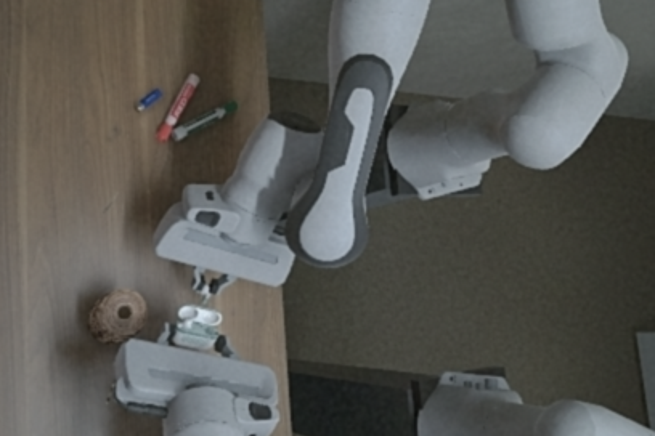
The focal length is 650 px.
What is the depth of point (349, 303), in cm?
213.3
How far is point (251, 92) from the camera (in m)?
1.099
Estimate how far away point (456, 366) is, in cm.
229.0
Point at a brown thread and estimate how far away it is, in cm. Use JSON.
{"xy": [108, 329], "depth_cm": 85.2}
